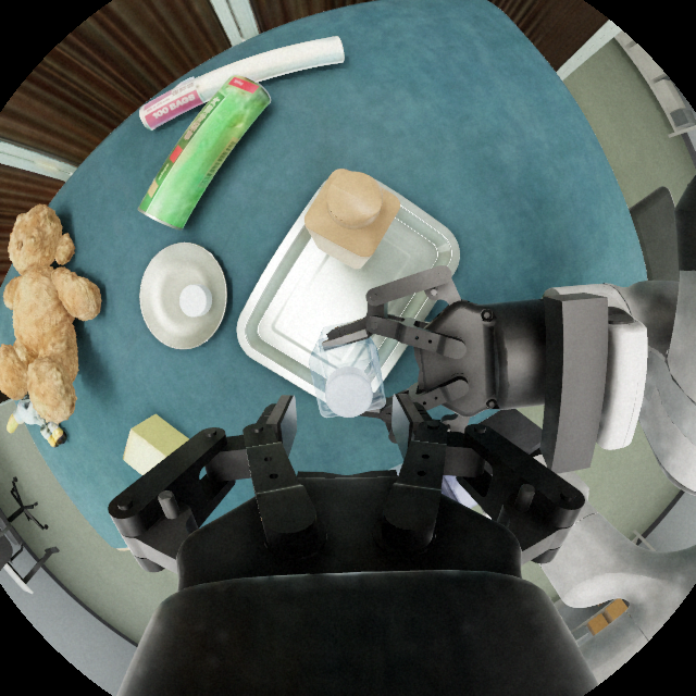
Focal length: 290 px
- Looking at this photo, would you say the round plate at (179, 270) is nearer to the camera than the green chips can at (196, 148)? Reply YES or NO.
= NO
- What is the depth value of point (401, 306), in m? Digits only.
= 0.331
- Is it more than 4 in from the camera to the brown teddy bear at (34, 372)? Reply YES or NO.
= YES
